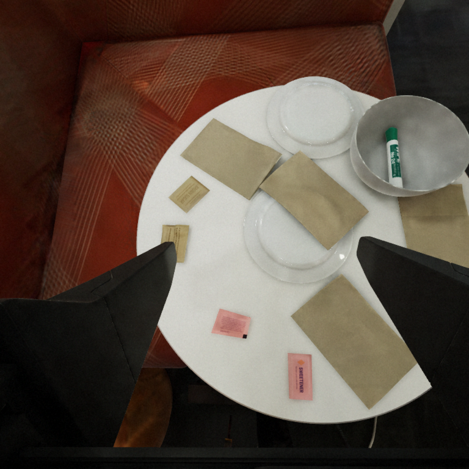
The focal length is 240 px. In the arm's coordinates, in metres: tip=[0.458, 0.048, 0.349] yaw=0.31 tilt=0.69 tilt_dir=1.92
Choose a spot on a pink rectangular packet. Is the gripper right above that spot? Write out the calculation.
Pink rectangular packet: pixel (301, 372)
Going straight down, the gripper lands at: (255, 279)
Offset right in the picture ≈ 0.064 m
Offset up in the picture ≈ -0.140 m
Picture right, in the arm's axes = (cos(yaw), sin(yaw)) = (cos(0.31), sin(0.31)) = (0.952, 0.305)
Picture up, in the arm's axes = (-sin(yaw), cos(yaw)) = (-0.305, 0.952)
Move = offset right × picture right + offset up × picture up = 0.064 × (0.952, 0.305) + (-0.140) × (-0.305, 0.952) = (0.104, -0.114) m
Target = tip + move = (0.458, 0.048) + (0.104, -0.114) = (0.562, -0.066) m
Distance to move = √(0.104² + (-0.114)²) = 0.154 m
Lined up (within 0.02 m)? 0.154 ≥ 0.02, so no
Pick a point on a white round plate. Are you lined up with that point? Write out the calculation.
White round plate: pixel (307, 116)
Going straight down, the gripper lands at: (255, 279)
Offset right in the picture ≈ 0.110 m
Offset up in the picture ≈ 0.305 m
Picture right, in the arm's axes = (cos(yaw), sin(yaw)) = (cos(0.31), sin(0.31)) = (0.952, 0.305)
Picture up, in the arm's axes = (-sin(yaw), cos(yaw)) = (-0.305, 0.952)
Move = offset right × picture right + offset up × picture up = 0.110 × (0.952, 0.305) + 0.305 × (-0.305, 0.952) = (0.012, 0.324) m
Target = tip + move = (0.458, 0.048) + (0.012, 0.324) = (0.470, 0.372) m
Distance to move = √(0.012² + 0.324²) = 0.324 m
Lined up (within 0.02 m)? 0.324 ≥ 0.02, so no
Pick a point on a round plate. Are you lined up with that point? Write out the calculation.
Round plate: pixel (296, 259)
Going straight down, the gripper lands at: (255, 279)
Offset right in the picture ≈ 0.068 m
Offset up in the picture ≈ 0.032 m
Picture right, in the arm's axes = (cos(yaw), sin(yaw)) = (cos(0.31), sin(0.31)) = (0.952, 0.305)
Picture up, in the arm's axes = (-sin(yaw), cos(yaw)) = (-0.305, 0.952)
Move = offset right × picture right + offset up × picture up = 0.068 × (0.952, 0.305) + 0.032 × (-0.305, 0.952) = (0.055, 0.051) m
Target = tip + move = (0.458, 0.048) + (0.055, 0.051) = (0.513, 0.099) m
Distance to move = √(0.055² + 0.051²) = 0.075 m
Lined up (within 0.02 m)? 0.075 ≥ 0.02, so no
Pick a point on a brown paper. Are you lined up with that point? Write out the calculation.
Brown paper: pixel (219, 141)
Going straight down, the gripper lands at: (255, 279)
Offset right in the picture ≈ -0.061 m
Offset up in the picture ≈ 0.271 m
Picture right, in the arm's axes = (cos(yaw), sin(yaw)) = (cos(0.31), sin(0.31)) = (0.952, 0.305)
Picture up, in the arm's axes = (-sin(yaw), cos(yaw)) = (-0.305, 0.952)
Move = offset right × picture right + offset up × picture up = -0.061 × (0.952, 0.305) + 0.271 × (-0.305, 0.952) = (-0.141, 0.239) m
Target = tip + move = (0.458, 0.048) + (-0.141, 0.239) = (0.317, 0.287) m
Distance to move = √((-0.141)² + 0.239²) = 0.277 m
Lined up (within 0.02 m)? 0.277 ≥ 0.02, so no
